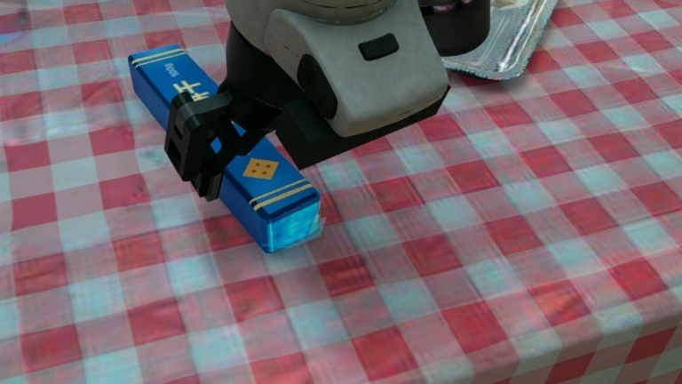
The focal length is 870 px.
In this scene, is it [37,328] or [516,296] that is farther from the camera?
[516,296]

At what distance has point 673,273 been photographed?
592 millimetres

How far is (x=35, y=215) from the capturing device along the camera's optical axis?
1.964 feet

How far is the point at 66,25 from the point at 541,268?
47.0 centimetres

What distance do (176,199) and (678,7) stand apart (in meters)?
0.55

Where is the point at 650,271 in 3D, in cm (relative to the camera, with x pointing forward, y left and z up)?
(59.2, -21.1, -5.4)

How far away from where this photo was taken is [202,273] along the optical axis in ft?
1.86

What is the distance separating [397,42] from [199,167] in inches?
6.40

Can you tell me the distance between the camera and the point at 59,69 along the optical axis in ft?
2.38

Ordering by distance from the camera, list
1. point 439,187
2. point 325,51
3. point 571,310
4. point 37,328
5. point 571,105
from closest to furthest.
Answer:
point 325,51 < point 37,328 < point 571,310 < point 439,187 < point 571,105

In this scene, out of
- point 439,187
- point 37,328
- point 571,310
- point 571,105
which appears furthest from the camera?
point 571,105

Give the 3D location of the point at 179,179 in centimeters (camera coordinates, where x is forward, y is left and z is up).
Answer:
(63.5, 11.8, 0.9)

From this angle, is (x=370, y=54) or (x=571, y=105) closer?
(x=370, y=54)

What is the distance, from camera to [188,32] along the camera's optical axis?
2.559ft

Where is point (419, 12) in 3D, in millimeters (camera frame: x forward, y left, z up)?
(439, -40, 90)

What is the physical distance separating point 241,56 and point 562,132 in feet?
1.08

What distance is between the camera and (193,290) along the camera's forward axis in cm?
55.7

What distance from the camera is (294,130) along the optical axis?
0.43m

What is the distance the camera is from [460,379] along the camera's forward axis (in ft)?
1.71

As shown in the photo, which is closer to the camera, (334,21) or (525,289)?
(334,21)

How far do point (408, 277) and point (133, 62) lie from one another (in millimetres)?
278

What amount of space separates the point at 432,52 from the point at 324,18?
0.06 meters

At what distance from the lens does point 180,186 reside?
62.9 centimetres
